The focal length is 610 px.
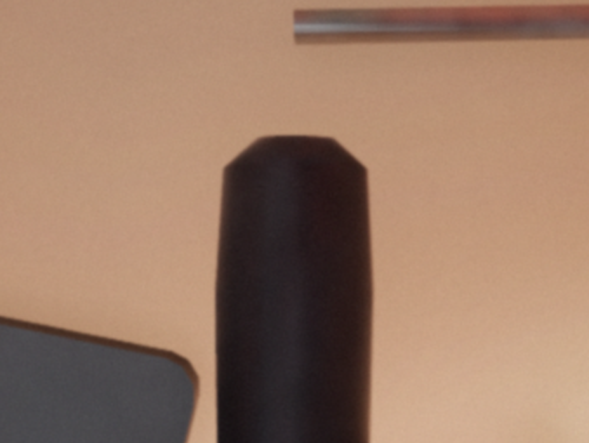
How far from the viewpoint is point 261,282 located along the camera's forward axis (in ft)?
0.237

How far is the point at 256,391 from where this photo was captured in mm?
73

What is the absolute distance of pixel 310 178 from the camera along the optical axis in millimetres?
72

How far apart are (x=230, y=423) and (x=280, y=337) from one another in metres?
0.013

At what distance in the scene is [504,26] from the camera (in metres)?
0.115

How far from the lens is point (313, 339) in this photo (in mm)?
72

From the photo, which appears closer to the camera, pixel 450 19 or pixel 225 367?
pixel 225 367

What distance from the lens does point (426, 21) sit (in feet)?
0.378

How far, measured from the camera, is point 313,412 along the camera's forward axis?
7.3 centimetres

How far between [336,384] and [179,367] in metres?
0.061

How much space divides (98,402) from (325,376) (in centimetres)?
7.2

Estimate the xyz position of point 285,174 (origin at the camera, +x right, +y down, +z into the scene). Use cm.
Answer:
(-0.1, -0.6, 7.2)

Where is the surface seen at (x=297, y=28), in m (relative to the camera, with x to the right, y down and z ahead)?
(0.001, -0.038, 0.116)

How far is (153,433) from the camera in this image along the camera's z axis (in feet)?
0.419

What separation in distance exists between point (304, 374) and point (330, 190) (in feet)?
0.071

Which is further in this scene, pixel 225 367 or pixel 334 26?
pixel 334 26

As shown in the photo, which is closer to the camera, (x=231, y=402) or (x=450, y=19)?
(x=231, y=402)
